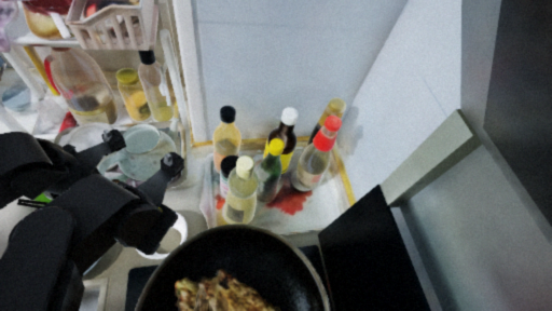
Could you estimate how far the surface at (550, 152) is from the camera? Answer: 160 mm.
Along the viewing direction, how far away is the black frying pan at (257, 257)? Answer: 574 mm.
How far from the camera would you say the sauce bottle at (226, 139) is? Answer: 621 mm.
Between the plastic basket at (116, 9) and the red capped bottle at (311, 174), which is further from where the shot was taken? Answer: The red capped bottle.
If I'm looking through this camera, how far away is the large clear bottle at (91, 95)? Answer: 684 mm.
